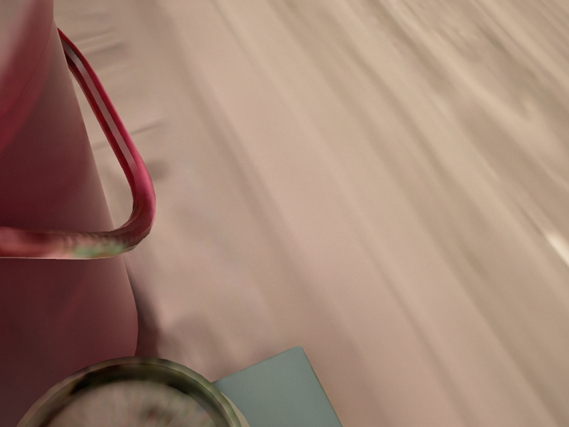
Query: Measure the straight-line distance from the surface at <113, 250> to the surface at <55, 35>. Use centimeters.
Result: about 5.7cm
Query: Please tell me the depth of the surface at <269, 389> as seen from the camera. Use centimeters.
Result: about 26.8cm
Query: Please determine whether the surface at <33, 130> is closer to the camera than the surface at <65, 304>. (Y/N)
Result: Y
Query: does the surface at <113, 250> sit closer to the lens than the surface at <217, 401> does
(Y/N)
Result: N
Query: quick q: the surface at <27, 161> under 40cm from the cam? (Y/N)
Result: Y
